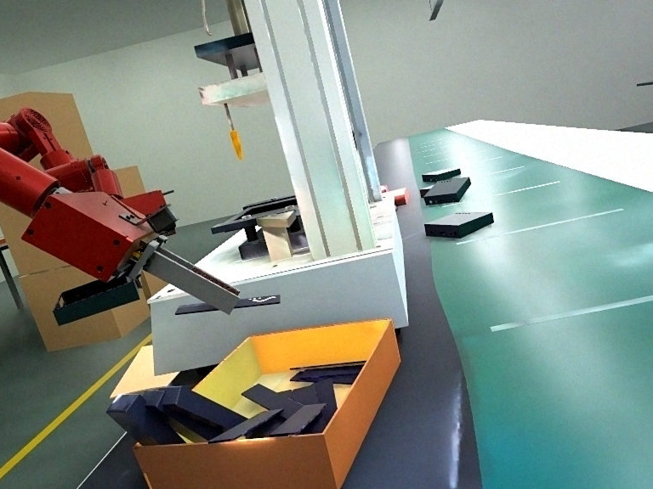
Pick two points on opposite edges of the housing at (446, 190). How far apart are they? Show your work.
Physical size ≈ 12.4 cm
Opposite edges: (425, 194), (467, 188)
Size in pixels = √((467 - 425)² + (194 - 188)²) = 42 px
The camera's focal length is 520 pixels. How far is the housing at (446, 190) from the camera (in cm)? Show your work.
Distance from the camera = focal length · physical size / size in pixels = 520 · 12.4 / 42 = 153.5 cm
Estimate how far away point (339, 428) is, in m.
0.42
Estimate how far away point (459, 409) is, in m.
0.48
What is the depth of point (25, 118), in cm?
116.0
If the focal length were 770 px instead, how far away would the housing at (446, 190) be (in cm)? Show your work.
Distance from the camera = focal length · physical size / size in pixels = 770 · 12.4 / 42 = 227.3 cm
